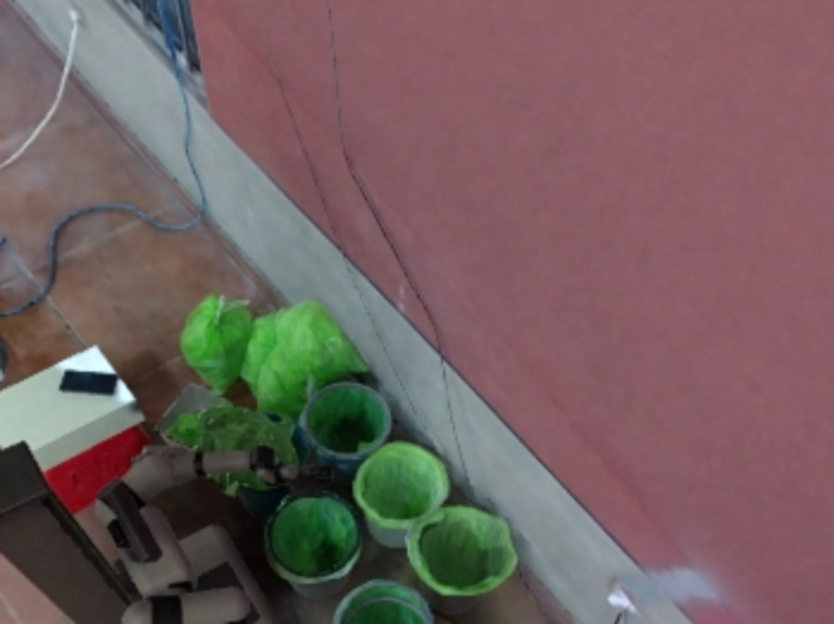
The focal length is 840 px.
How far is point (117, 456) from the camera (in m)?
2.550
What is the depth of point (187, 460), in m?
2.184
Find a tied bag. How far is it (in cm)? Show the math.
Location: (227, 327)
Endpoints: (208, 385), (222, 295)
Apparent size = sqrt((222 - 208)^2 + (385 - 295)^2) = 91 px
Actual size: about 30.5 cm
Depth = focal length * actual size / apparent size = 840 * 30.5 / 91 = 281.5 cm
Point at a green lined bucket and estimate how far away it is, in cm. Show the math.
Location: (444, 568)
Endpoints: (446, 507), (479, 600)
Apparent size = sqrt((479 - 446)^2 + (600 - 507)^2) = 99 px
Actual size: about 28.9 cm
Depth = focal length * actual size / apparent size = 840 * 28.9 / 99 = 245.2 cm
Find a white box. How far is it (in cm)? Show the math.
Location: (44, 410)
Endpoints: (40, 371), (80, 452)
Apparent size = sqrt((80 - 40)^2 + (452 - 371)^2) = 90 px
Actual size: about 25.8 cm
Depth = focal length * actual size / apparent size = 840 * 25.8 / 90 = 240.8 cm
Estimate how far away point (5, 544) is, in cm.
140.1
